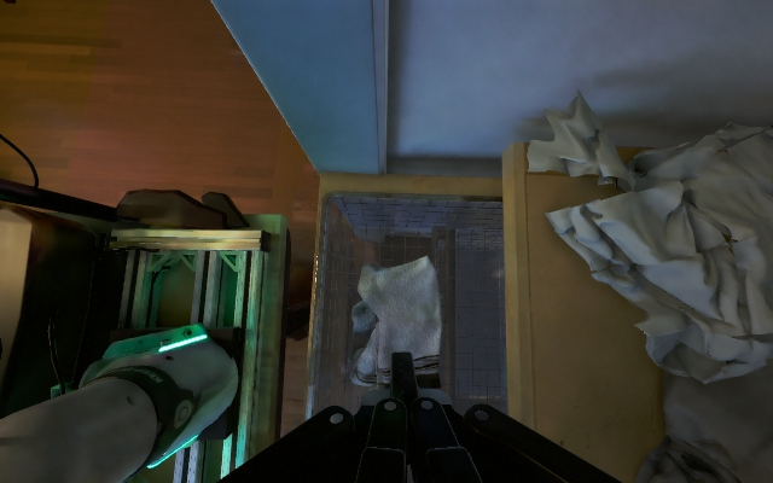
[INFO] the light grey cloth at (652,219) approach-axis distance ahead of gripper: 12.2cm
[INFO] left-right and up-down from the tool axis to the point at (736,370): 30.9cm to the right; 5.7cm down
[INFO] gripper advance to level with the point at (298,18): 7.9cm
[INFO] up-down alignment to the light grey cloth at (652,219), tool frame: 7.9cm up
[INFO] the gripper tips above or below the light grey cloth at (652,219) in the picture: Below
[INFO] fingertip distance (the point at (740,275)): 31.7cm
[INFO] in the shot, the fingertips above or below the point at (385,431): Above
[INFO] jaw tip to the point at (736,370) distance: 32.8cm
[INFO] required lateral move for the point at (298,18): Left
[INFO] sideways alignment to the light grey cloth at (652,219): 25.0cm to the right
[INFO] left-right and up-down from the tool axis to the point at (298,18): 7.4cm to the left; 23.0cm up
